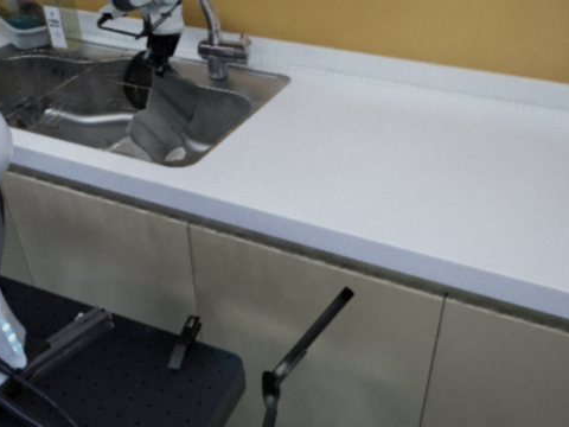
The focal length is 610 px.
The estimated distance from the grey cloth @ <148, 123> to the white plastic tray @ <30, 39> is 0.57 m.
The photo places the silver faucet lever handle @ <243, 46> at a depth of 1.40 m.
The real-world distance between pixel <314, 29> and the silver faucet lever handle @ <243, 46> is approximately 0.20 m.
Comparing how far the white plastic tray @ <30, 39> and the grey cloth @ <148, 123> are from the camera, the nearer is the grey cloth.
The real-world distance between pixel <345, 121> and pixel <33, 332> is approximately 0.73 m.
The z-distance from the camera to pixel <127, 369> is 0.88 m.
The segment joining pixel <314, 110> and pixel <276, 348> has a length of 0.51 m.
